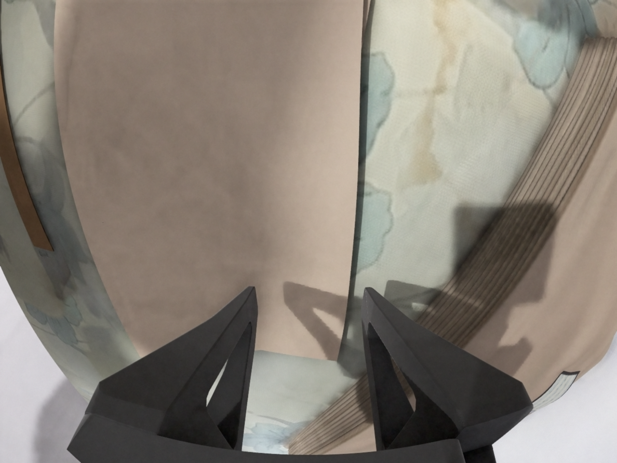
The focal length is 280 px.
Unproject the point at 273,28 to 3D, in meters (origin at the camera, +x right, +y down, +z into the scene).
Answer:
(-0.012, -0.070, 0.080)

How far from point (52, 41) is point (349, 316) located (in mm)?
219

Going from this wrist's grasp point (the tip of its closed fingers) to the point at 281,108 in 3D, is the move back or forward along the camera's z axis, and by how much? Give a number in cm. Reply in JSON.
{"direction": "back", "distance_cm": 2.1}

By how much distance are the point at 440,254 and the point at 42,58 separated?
23.3 centimetres

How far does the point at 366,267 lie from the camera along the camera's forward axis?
0.439ft

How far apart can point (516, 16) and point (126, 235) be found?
0.210m

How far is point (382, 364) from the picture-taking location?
94 millimetres

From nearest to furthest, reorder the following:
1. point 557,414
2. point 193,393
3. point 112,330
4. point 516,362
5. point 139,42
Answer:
point 193,393 < point 139,42 < point 516,362 < point 112,330 < point 557,414

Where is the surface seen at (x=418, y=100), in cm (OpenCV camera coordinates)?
(4.3, -5.1, 9.6)

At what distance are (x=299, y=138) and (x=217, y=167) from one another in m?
0.034

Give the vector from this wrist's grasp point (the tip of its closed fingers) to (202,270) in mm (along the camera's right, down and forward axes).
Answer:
(-52, -9, 14)

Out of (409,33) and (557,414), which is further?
(557,414)

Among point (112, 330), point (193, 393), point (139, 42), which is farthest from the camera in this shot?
point (112, 330)

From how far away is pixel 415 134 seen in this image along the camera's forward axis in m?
0.103

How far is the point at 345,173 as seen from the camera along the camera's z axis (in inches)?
4.18

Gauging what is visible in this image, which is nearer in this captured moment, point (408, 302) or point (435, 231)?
point (435, 231)

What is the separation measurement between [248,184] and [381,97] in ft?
0.202

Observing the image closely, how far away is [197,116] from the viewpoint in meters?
0.095

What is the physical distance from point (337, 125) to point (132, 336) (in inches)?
7.51

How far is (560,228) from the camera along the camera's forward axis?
0.080 metres

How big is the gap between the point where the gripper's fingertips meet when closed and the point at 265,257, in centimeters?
2.7

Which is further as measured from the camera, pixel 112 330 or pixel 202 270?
pixel 112 330

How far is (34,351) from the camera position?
314 mm

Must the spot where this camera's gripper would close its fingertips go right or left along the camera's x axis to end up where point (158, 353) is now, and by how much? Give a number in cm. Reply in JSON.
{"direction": "left", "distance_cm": 3.6}

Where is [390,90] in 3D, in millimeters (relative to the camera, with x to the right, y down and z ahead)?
(31, -53, 95)

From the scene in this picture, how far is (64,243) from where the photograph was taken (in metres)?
0.133

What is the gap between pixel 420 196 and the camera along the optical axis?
0.379 feet
